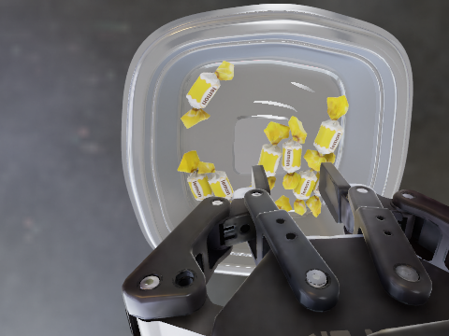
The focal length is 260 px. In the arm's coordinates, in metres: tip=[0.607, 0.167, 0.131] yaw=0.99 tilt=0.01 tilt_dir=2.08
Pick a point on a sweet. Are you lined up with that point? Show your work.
Sweet: at (325, 142)
Going straight down, the gripper lands at: (280, 153)
Gap right in the picture ~ 0.030 m
Gap up in the picture ~ 0.014 m
Picture right, in the arm's axes = (cos(yaw), sin(yaw)) = (cos(0.99), sin(0.99)) = (0.549, 0.836)
Picture up, in the arm's axes = (-sin(yaw), cos(yaw)) = (-0.836, 0.549)
Move = gap right * picture right + gap up * picture up = 0.030 * (0.549, 0.836) + 0.014 * (-0.836, 0.549) = (0.005, 0.033) m
Goal = tip + move = (0.607, 0.167) + (0.005, 0.033) = (0.612, 0.200) m
Distance to move = sqrt(0.005**2 + 0.033**2) = 0.033 m
Lined up (within 0.02 m)? 0.033 >= 0.02, so no
